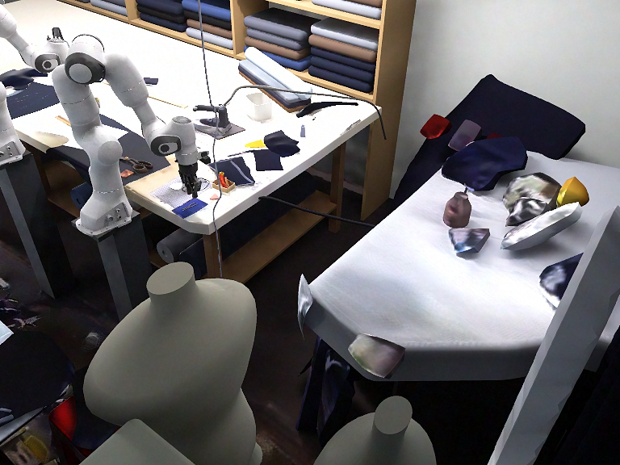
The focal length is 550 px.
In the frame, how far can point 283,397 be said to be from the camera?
2594 millimetres

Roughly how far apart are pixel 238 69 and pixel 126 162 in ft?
3.682

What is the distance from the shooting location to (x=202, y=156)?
2149 mm

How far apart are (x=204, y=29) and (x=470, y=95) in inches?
72.86

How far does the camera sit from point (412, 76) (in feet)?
10.855

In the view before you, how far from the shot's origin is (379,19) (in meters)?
2.932

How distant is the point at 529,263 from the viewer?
2.020 meters

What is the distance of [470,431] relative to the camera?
2477 mm

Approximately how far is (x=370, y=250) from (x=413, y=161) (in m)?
1.540

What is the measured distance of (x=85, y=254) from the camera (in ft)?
10.998

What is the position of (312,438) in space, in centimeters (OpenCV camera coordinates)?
(1.3, 91.7, 243.2)

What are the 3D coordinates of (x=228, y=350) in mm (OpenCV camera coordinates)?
(-173, 250, 1155)

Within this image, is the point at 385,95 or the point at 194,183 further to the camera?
the point at 385,95

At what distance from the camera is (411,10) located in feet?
10.016

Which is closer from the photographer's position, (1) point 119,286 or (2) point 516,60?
(1) point 119,286

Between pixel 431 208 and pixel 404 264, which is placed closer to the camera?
pixel 404 264

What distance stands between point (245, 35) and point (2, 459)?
2762 mm

